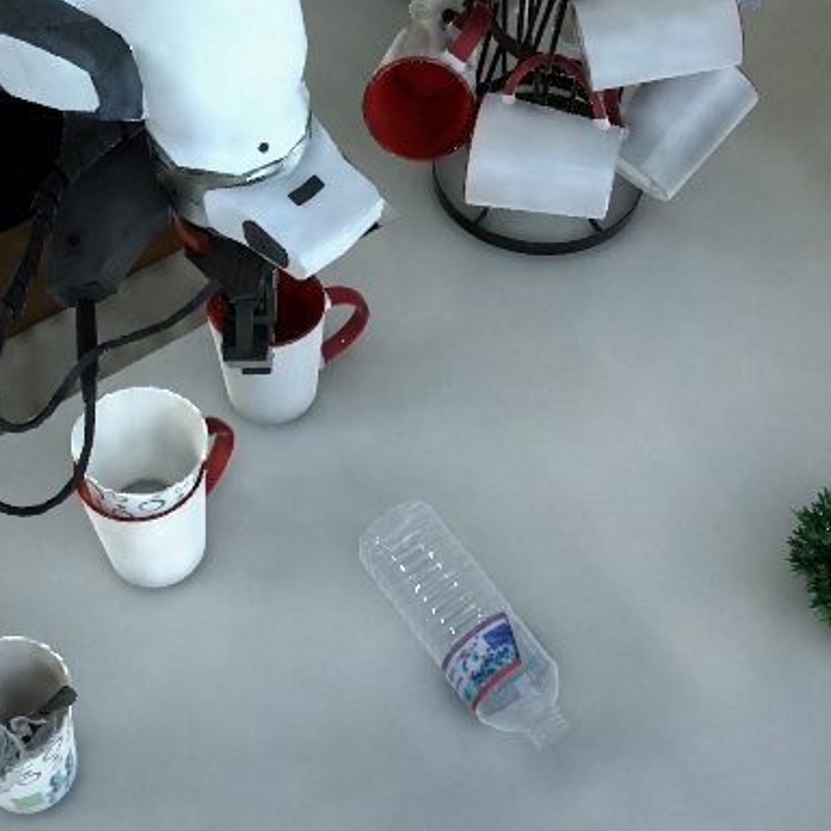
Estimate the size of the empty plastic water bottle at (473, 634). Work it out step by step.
True span ~ 19.4 cm
Edges: (381, 517), (556, 741)
Span in the image = sqrt((556 - 381)**2 + (741 - 517)**2) = 284 px
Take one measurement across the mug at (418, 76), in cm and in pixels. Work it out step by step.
True span ~ 8.2 cm
Edges: (376, 70), (476, 86)
Span in the image = sqrt((476 - 376)**2 + (86 - 70)**2) = 101 px
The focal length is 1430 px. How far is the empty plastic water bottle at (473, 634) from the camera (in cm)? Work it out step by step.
Depth = focal length * true span / span in the image = 1430 * 19.4 / 284 = 97.7 cm
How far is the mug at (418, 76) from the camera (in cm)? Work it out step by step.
Depth = focal length * true span / span in the image = 1430 * 8.2 / 101 = 116.1 cm
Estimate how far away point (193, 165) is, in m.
0.748
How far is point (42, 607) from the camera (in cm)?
103.6
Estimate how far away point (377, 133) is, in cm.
115.8
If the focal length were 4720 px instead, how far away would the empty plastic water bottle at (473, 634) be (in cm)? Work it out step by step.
Depth = focal length * true span / span in the image = 4720 * 19.4 / 284 = 322.4 cm
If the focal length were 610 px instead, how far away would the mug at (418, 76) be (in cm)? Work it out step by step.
Depth = focal length * true span / span in the image = 610 * 8.2 / 101 = 49.5 cm
